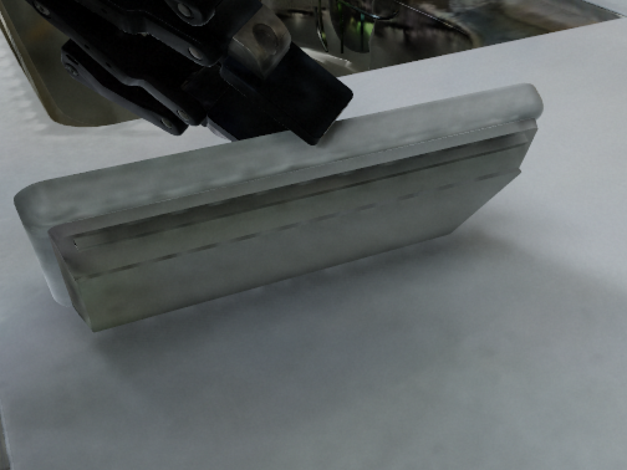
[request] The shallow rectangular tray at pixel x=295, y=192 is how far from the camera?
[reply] Around 9.2 in.
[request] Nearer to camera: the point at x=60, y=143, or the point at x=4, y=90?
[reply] The nearer one is the point at x=60, y=143.
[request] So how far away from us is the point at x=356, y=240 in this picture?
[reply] 11.6 in from the camera.
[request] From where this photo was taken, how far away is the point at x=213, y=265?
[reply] 10.3 in or so.
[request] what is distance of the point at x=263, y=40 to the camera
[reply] It's roughly 8.7 in from the lens.
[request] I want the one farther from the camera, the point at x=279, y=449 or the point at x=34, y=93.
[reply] The point at x=34, y=93, by depth.
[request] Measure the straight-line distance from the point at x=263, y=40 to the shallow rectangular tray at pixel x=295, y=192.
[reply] They're about 1.8 in apart.
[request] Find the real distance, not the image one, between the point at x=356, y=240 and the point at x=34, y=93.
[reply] I get 12.1 in.
